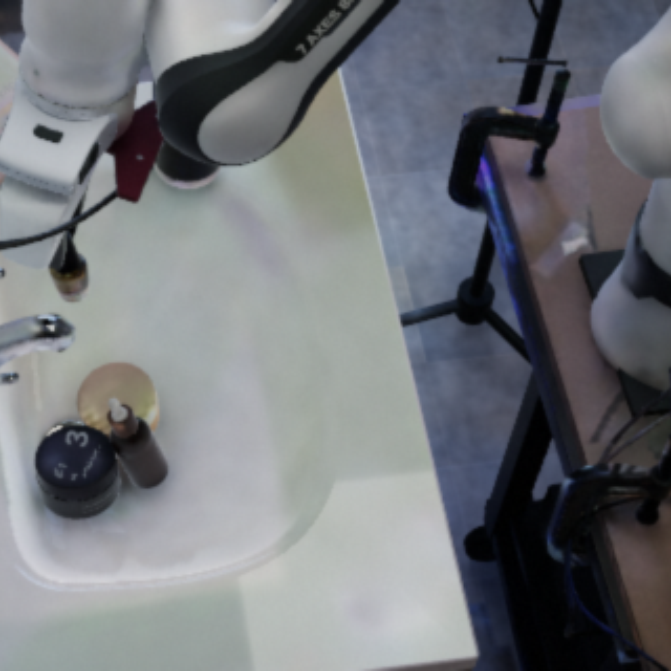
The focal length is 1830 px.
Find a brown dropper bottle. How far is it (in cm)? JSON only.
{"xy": [139, 447], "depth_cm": 158.6}
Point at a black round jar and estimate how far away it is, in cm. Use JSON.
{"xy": [91, 510], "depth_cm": 161.4}
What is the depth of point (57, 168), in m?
1.305
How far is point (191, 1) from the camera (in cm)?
125.0
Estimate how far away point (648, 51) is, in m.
1.319
